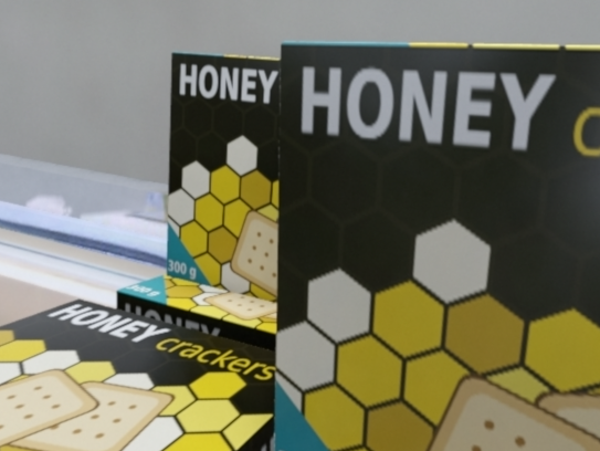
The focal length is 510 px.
camera range to point [303, 67] (centimeters) = 12.6
point [178, 371] z-depth (centimeters) = 21.0
point [267, 407] camera depth (centimeters) = 18.5
point [261, 59] range from camera (centimeters) = 25.8
3D dist point [479, 327] to point [178, 371] (centimeters) = 13.2
camera range to point [398, 418] (centimeters) = 13.2
point [539, 387] distance to camera (centimeters) = 11.2
